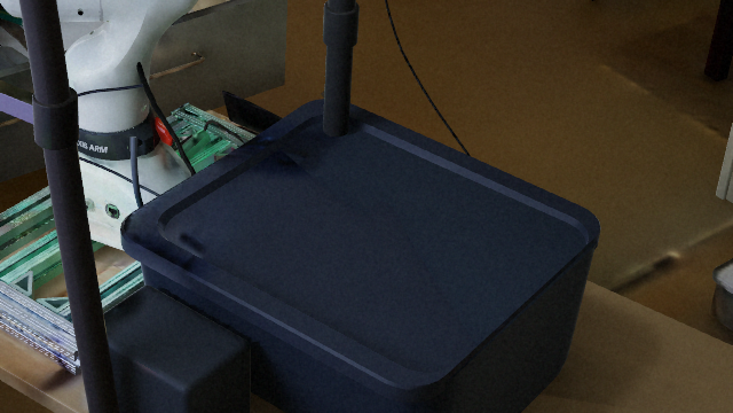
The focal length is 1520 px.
**Question:** the camera and the surface at x=419, y=200 less than 140 cm apart?
a. No b. Yes
**Answer:** a

**Question:** How far is the surface at x=277, y=31 from me, looking through this camera?
a. 174 cm b. 254 cm
**Answer:** b

**Question:** Tell me how far into the scene the surface at x=282, y=2 sits, measured from the camera.
a. 626 cm b. 397 cm c. 159 cm d. 251 cm
**Answer:** d

**Question:** The surface at x=111, y=195 or the surface at x=269, y=46: which one is nearer the camera?
a. the surface at x=269, y=46 b. the surface at x=111, y=195
**Answer:** b

